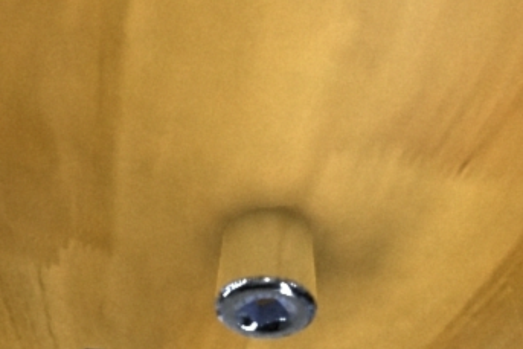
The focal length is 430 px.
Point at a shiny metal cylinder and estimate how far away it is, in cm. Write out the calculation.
Location: (261, 308)
Opposite edges: (265, 207), (265, 339)
Span in pixels = 339 − 207 = 132 px
Actual span ≈ 3.8 cm
Distance = focal length × actual span ÷ span in pixels = 430 × 3.8 ÷ 132 = 12.4 cm
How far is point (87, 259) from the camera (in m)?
0.135
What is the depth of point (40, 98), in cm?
10.2
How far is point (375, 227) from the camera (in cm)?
12.8
